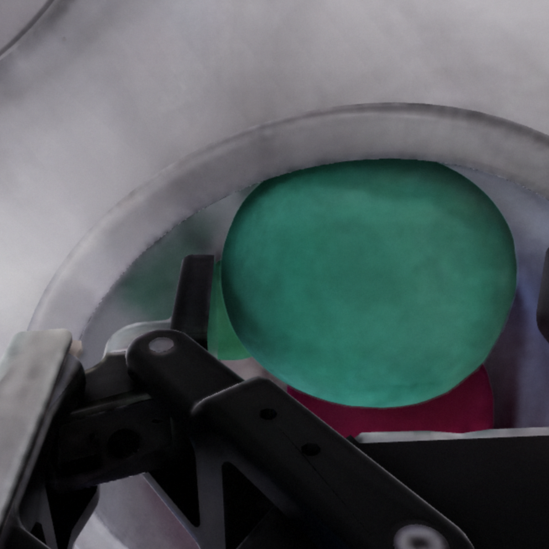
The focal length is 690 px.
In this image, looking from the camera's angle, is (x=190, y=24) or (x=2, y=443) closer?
(x=2, y=443)

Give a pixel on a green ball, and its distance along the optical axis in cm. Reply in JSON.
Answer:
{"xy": [394, 269], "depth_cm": 13.5}

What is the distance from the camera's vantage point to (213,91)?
131mm

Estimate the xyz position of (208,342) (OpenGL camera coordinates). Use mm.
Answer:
(-12, -13, -130)

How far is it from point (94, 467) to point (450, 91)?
0.096 metres

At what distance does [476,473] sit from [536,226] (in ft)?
0.353

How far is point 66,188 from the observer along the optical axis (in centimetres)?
13.8

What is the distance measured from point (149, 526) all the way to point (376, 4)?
0.154 m

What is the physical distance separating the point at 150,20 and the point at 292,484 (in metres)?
0.085

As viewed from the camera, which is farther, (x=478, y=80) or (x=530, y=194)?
(x=530, y=194)

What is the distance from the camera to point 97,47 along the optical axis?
12.5 cm

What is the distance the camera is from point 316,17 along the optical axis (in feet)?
0.414

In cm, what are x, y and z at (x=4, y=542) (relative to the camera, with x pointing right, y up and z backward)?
(-3.0, -3.0, -7.9)

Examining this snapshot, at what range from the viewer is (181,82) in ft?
0.426

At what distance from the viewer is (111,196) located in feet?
0.459

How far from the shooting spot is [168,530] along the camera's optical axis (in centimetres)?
20.8

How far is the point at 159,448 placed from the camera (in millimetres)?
120

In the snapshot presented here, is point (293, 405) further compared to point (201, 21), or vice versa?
point (201, 21)
